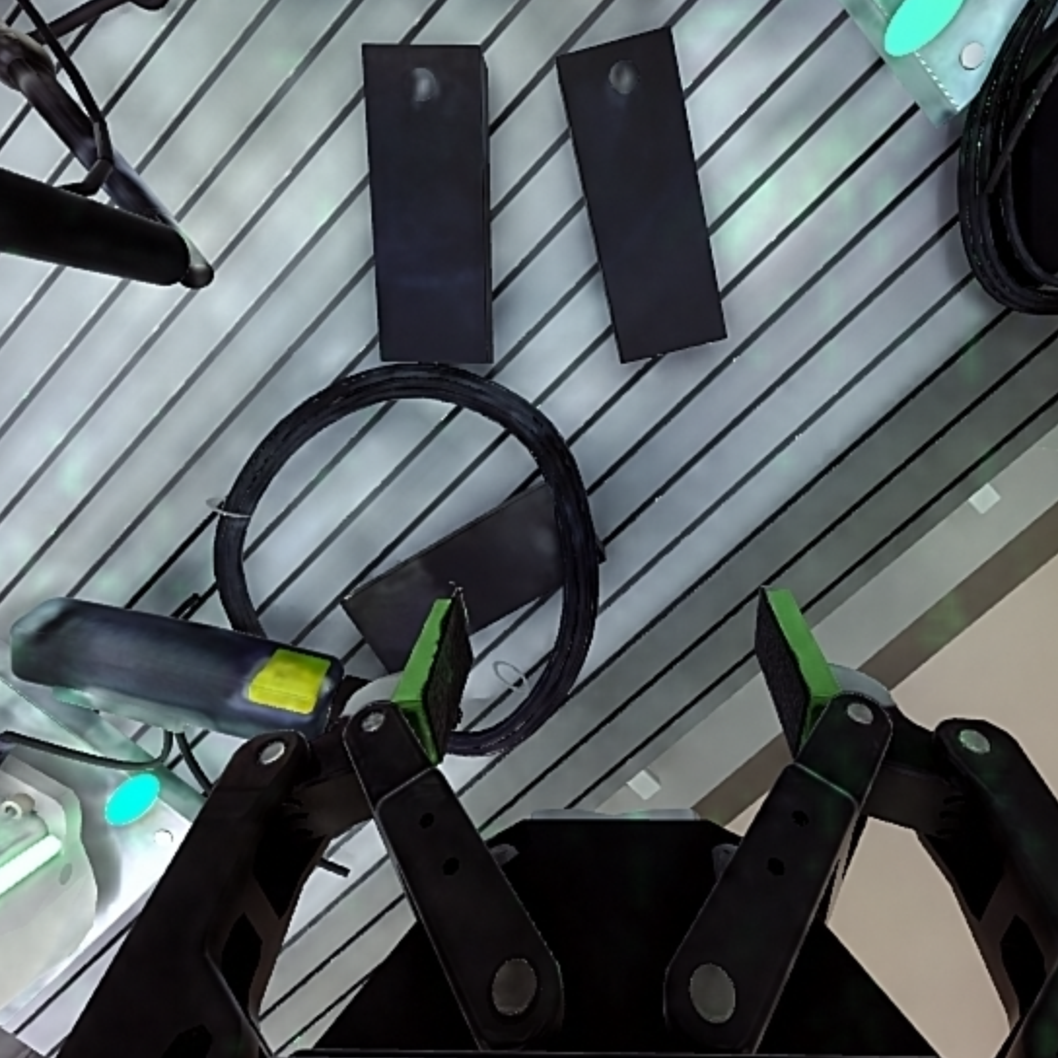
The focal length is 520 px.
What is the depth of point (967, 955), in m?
0.186
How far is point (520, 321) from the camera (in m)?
0.295
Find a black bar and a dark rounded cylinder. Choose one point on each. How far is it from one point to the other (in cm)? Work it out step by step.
Black bar: at (631, 96), depth ~ 25.5 cm
Dark rounded cylinder: at (281, 693), depth ~ 27.5 cm
Gap across the image ~ 35.5 cm
Depth gap = 27.5 - 25.5 = 2.0 cm
Straight-line distance = sqrt(gap across the image**2 + depth gap**2) = sqrt(35.5**2 + 2.0**2) = 35.6 cm
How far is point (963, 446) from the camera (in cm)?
30.8
